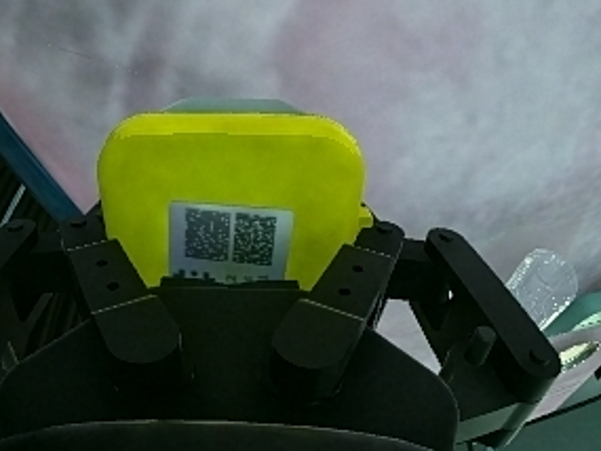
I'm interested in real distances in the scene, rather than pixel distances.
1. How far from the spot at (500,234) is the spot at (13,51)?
roughly 0.374 m
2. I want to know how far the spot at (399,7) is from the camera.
roughly 0.181 m
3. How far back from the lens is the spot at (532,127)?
roughly 0.242 m
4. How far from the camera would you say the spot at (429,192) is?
roughly 0.281 m
